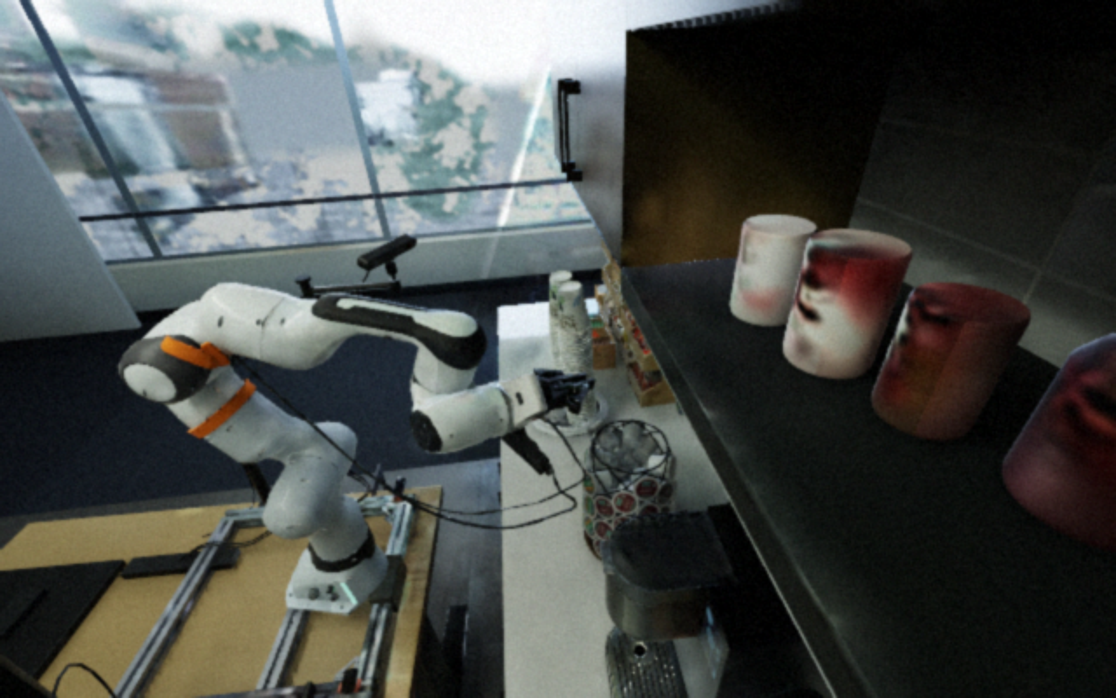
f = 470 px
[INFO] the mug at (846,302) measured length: 5.6 in
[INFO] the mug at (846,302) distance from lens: 16.2 in
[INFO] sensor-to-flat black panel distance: 45.2 in
